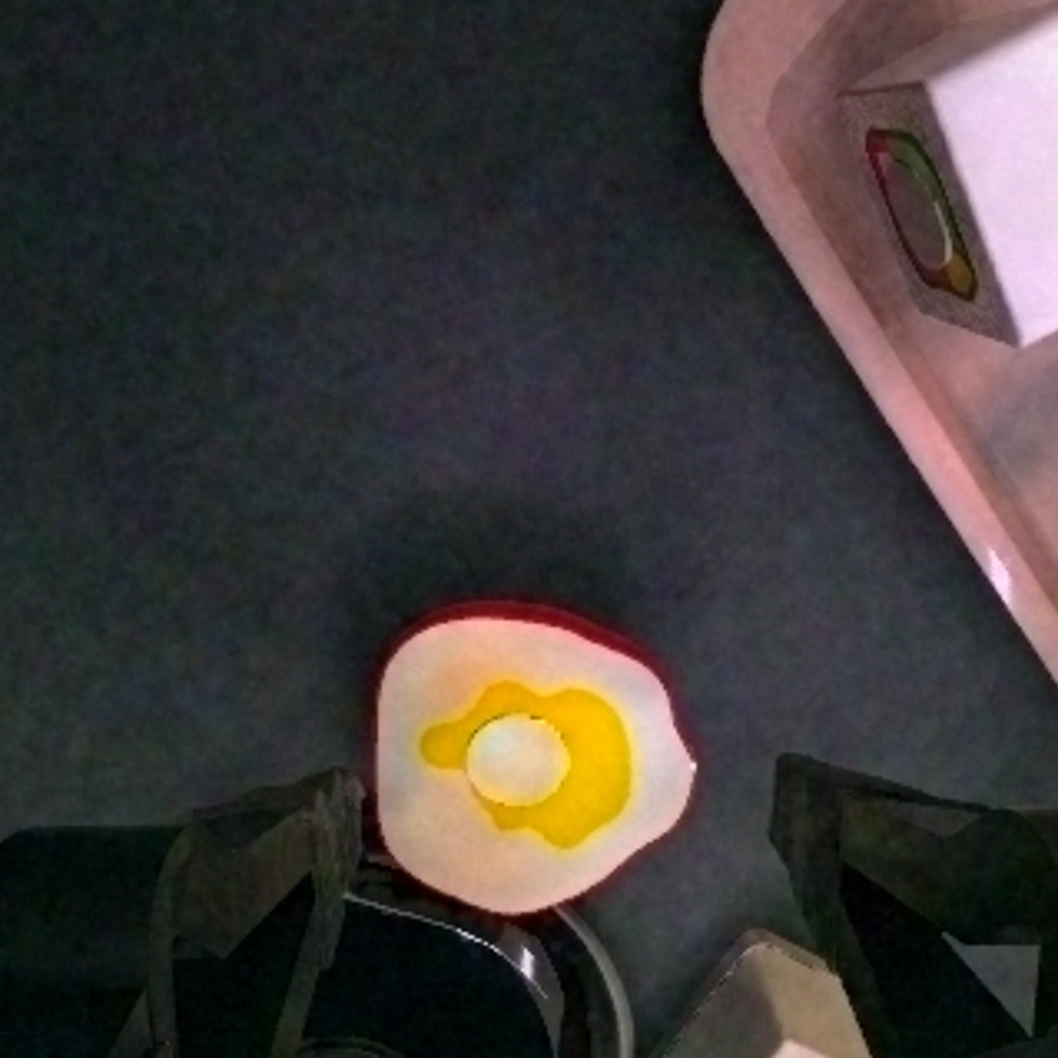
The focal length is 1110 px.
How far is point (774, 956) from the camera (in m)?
0.22
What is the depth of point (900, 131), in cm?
15.0
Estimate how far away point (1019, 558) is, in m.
0.19
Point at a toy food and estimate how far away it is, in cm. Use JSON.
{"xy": [525, 718], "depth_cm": 17.8}
